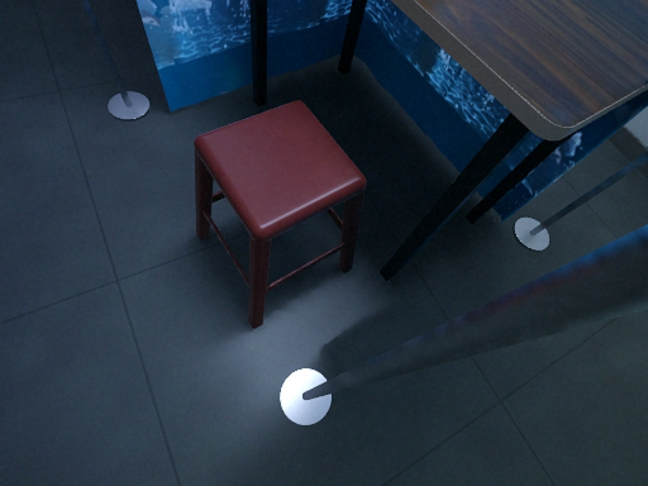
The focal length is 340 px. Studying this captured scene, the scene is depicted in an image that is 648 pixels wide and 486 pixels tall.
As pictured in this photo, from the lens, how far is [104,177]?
1126mm

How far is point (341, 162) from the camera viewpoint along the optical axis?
2.352 feet

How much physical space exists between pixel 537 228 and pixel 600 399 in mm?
574

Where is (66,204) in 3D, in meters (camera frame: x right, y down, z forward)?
(-0.799, -0.120, 1.066)

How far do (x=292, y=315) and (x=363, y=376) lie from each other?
684 mm

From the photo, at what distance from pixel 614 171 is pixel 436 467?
149.3 cm

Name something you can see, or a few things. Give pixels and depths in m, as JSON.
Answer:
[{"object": "red stool", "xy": [286, 158], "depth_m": 0.699}]

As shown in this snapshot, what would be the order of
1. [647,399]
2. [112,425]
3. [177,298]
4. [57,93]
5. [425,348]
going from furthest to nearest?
[57,93] → [647,399] → [177,298] → [112,425] → [425,348]

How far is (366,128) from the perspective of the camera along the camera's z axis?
55.51 inches

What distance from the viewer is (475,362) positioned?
1.049m

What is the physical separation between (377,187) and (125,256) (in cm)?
86.9

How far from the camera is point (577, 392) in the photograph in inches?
41.66

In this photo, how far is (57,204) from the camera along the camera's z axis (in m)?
1.061

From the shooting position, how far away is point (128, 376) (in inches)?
34.97

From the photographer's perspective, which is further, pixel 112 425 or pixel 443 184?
pixel 443 184

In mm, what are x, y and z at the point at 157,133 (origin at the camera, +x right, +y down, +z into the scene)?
(-599, -394, 1236)

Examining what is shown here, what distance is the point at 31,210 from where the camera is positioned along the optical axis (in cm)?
103.9

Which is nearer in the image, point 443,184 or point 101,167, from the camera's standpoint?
point 101,167
